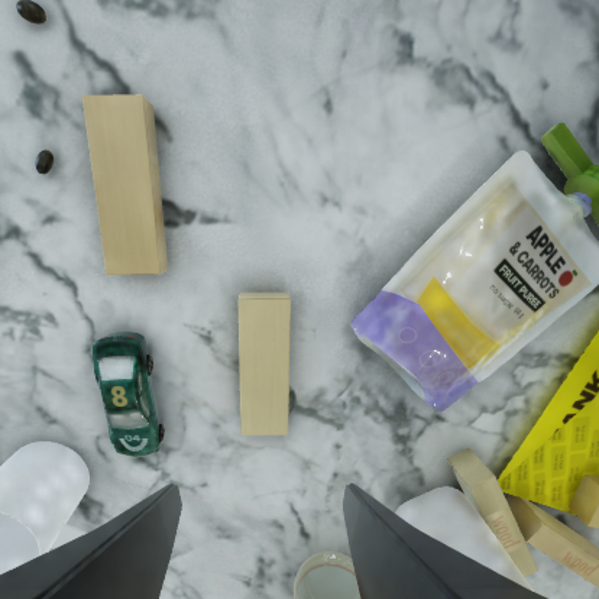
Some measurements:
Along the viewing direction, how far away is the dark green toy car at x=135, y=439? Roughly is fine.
18 cm
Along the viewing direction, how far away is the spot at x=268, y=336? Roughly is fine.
17 cm
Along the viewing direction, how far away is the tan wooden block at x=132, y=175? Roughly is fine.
15 cm
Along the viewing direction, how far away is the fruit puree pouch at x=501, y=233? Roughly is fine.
17 cm
